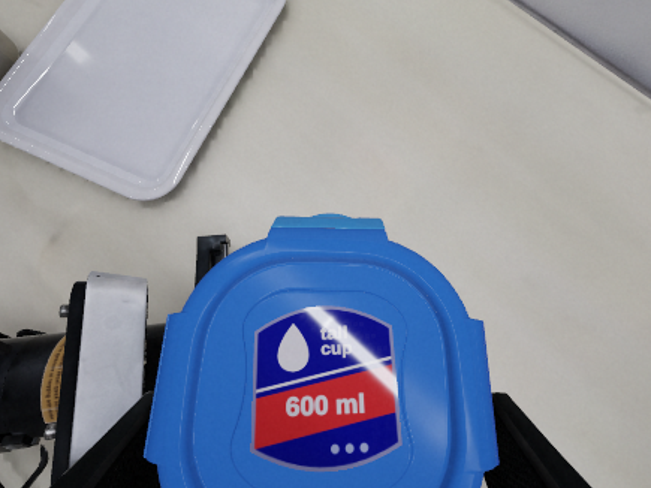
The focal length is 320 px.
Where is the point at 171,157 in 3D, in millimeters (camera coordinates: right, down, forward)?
(-134, -76, 286)

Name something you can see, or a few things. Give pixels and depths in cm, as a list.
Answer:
- white tray (171,45): 30.9 cm

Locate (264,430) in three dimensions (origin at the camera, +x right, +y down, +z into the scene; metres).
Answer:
(-0.015, 0.045, 0.080)

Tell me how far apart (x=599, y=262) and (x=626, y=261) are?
2.3 cm

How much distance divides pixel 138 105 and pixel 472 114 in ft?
1.00

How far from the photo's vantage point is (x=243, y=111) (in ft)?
0.97

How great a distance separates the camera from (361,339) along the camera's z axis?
85 mm

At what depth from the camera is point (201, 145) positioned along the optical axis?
0.951ft

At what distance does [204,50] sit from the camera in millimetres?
307

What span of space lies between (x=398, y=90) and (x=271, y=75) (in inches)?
4.75

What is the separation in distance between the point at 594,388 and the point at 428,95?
0.28m

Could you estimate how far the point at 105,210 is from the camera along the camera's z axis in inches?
11.05

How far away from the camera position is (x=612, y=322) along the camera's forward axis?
0.25 meters

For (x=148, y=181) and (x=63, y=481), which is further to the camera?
(x=148, y=181)

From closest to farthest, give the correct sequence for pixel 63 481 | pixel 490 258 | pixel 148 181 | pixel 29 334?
1. pixel 63 481
2. pixel 29 334
3. pixel 490 258
4. pixel 148 181

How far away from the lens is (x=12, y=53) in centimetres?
30.5

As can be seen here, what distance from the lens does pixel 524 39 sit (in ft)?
0.99

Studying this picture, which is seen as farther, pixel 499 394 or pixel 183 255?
pixel 183 255
